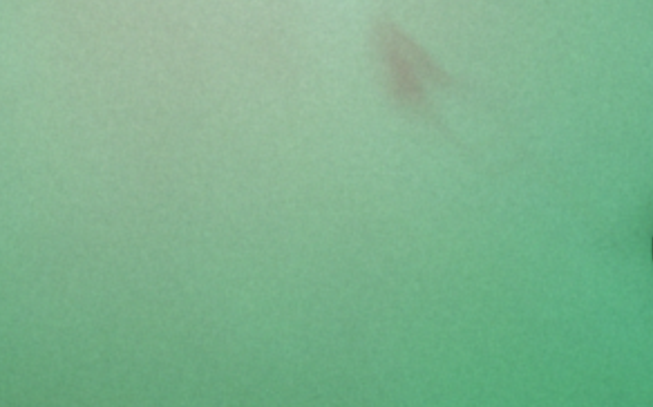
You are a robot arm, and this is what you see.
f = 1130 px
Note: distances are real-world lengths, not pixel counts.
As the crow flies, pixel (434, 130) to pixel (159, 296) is 82 millimetres.
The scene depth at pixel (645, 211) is 307 millimetres.
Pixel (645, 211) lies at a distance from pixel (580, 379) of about 49 millimetres.
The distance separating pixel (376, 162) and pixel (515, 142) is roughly 39 millimetres.
